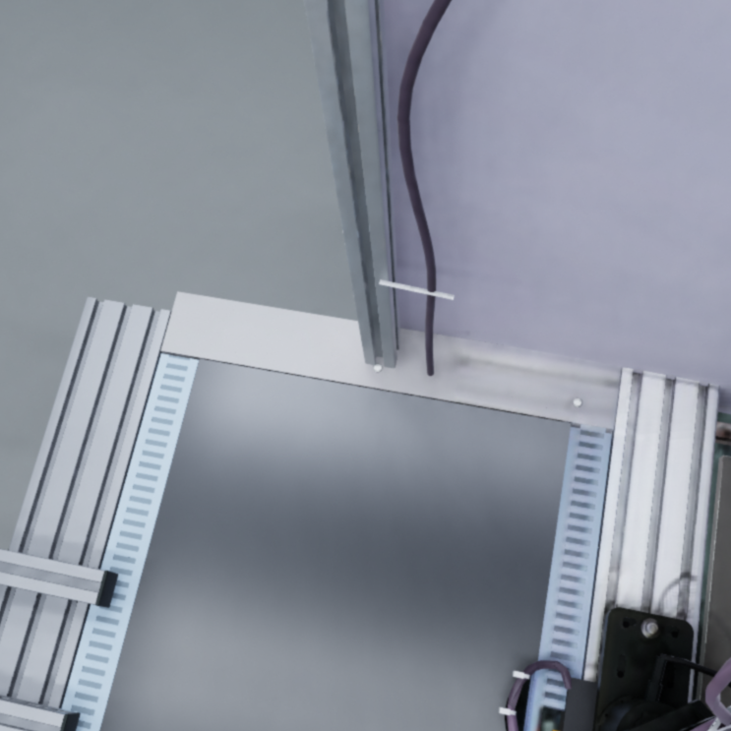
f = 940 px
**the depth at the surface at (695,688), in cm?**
80.9

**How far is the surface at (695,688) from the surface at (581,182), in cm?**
47.1

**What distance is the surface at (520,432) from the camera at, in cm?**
87.1

